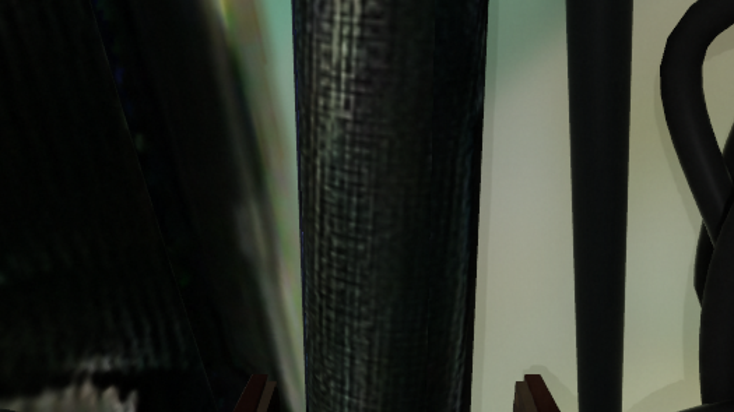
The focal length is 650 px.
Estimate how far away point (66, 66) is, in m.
0.135
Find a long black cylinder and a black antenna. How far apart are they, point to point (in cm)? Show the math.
Long black cylinder: pixel (367, 309), depth ≈ 11.9 cm
Black antenna: pixel (603, 278), depth ≈ 12.4 cm
Difference across the image ≈ 4.5 cm
Depth difference = 12.4 − 11.9 = 0.5 cm
Straight-line distance = √(difference across the image² + depth difference²) = √(4.5² + 0.5²) = 4.5 cm
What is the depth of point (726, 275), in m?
0.102
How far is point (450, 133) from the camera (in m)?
0.111
